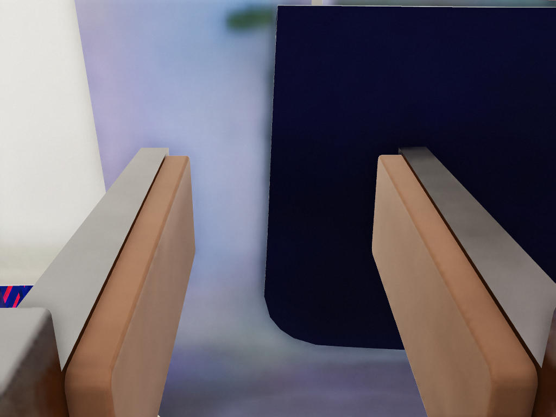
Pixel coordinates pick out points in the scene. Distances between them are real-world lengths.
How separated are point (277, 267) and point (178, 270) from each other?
5.6 cm

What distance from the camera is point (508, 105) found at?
0.107 m

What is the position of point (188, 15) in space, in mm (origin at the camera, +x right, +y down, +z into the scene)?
(-14, -31, 98)

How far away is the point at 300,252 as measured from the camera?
12.4cm

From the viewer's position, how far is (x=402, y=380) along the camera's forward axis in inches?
5.84

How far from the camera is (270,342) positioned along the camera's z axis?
5.48 inches

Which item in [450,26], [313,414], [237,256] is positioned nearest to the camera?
[450,26]

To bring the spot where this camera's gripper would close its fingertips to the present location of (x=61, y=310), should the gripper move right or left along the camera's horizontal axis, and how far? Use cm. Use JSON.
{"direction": "left", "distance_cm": 1.7}

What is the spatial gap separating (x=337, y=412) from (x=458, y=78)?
0.090 metres

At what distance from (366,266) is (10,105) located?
0.246ft

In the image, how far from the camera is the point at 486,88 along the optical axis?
0.346 ft

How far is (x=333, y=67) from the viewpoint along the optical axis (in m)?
0.102

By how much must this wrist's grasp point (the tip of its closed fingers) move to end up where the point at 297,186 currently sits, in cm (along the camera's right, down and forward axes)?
(0.3, -0.4, 2.9)

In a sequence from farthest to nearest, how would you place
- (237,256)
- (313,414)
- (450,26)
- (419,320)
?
(313,414) > (237,256) > (450,26) > (419,320)

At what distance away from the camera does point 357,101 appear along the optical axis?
0.347 feet

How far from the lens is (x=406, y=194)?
69 millimetres

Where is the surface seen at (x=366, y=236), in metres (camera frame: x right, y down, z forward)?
(0.018, 0.006, 0.122)

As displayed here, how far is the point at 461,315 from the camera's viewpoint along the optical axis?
4.7cm

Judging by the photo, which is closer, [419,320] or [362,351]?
[419,320]

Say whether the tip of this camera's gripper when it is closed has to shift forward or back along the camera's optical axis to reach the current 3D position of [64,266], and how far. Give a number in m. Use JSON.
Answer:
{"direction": "back", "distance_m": 0.033}

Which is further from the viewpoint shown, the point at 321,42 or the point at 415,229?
the point at 321,42

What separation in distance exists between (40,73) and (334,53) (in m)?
0.051

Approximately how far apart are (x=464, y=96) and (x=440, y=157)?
12 millimetres

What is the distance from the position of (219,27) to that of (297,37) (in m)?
0.013

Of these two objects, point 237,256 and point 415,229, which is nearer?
point 415,229

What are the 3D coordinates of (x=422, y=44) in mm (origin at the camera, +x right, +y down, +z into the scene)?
(24, -27, 101)

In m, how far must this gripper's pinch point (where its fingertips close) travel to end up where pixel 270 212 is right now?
0.032
